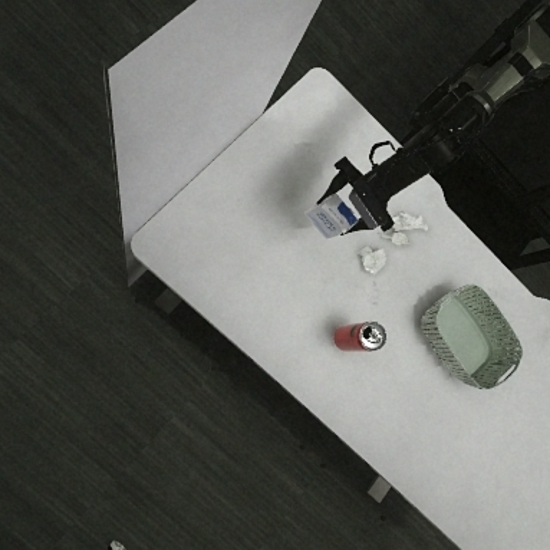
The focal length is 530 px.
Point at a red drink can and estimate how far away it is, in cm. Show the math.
Pixel: (349, 333)
Edges: (359, 323), (359, 351)
Apparent size = 351 − 323 = 28 px
Physical size ≈ 5.4 cm
Depth = focal length × physical size ÷ apparent size = 530 × 5.4 ÷ 28 = 102.2 cm
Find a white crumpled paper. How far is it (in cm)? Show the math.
Pixel: (376, 262)
Edges: (362, 247), (382, 266)
Apparent size = √((382 − 362)² + (266 − 247)²) = 28 px
Physical size ≈ 6.2 cm
Depth = focal length × physical size ÷ apparent size = 530 × 6.2 ÷ 28 = 117.4 cm
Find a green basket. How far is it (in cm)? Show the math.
Pixel: (451, 333)
Edges: (440, 361), (505, 318)
Apparent size = √((505 − 440)² + (361 − 318)²) = 78 px
Physical size ≈ 17.0 cm
Depth = focal length × physical size ÷ apparent size = 530 × 17.0 ÷ 78 = 115.5 cm
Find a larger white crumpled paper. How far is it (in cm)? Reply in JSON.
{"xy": [402, 218], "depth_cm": 119.9}
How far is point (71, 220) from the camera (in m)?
1.67
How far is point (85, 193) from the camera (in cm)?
169.8
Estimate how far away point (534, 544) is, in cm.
120.5
